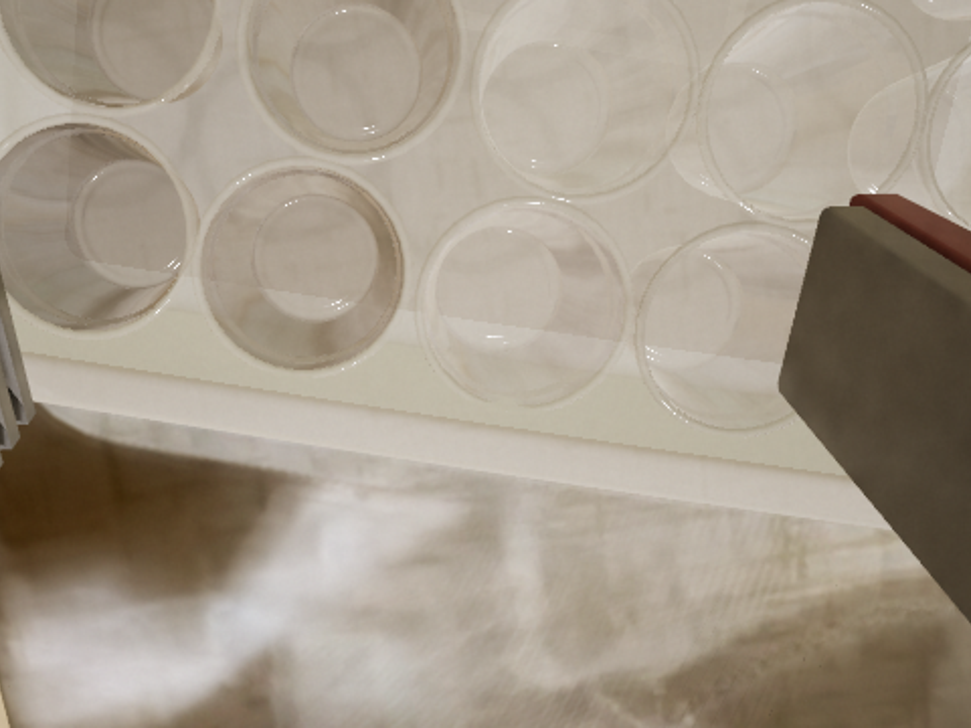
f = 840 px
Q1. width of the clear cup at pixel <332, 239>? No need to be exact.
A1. 4 centimetres

